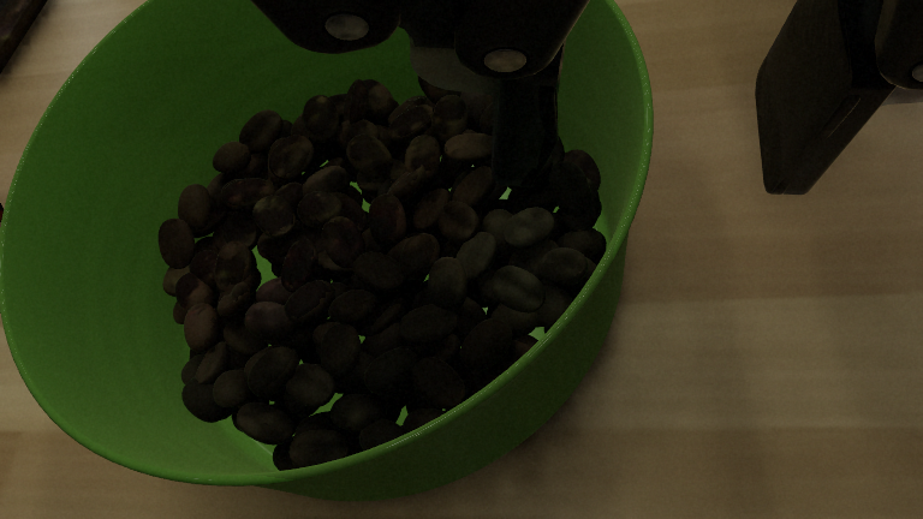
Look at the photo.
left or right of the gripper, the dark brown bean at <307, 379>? Left.
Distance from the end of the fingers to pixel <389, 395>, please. 66 millimeters.
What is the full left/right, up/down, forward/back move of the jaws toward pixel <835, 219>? 43 millimeters right, 0 millimeters down, 34 millimeters forward.
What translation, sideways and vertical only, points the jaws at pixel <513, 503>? 20 millimeters left, 54 millimeters down.
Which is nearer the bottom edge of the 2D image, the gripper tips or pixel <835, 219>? Pixel <835, 219>.
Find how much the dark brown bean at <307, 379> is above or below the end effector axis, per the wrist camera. 31 millimeters down.
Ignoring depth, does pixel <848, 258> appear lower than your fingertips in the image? Yes.
